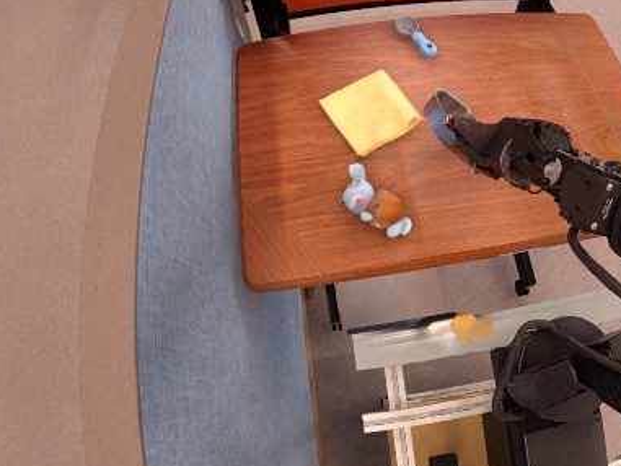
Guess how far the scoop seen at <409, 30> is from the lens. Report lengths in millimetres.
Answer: 592
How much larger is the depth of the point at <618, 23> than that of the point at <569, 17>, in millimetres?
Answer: 741
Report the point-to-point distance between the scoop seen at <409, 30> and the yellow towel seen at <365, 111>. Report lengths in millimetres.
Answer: 176
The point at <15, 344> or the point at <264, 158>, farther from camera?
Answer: point at <15, 344>
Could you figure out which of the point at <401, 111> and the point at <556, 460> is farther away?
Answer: point at <401, 111>
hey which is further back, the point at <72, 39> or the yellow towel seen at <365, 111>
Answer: point at <72, 39>
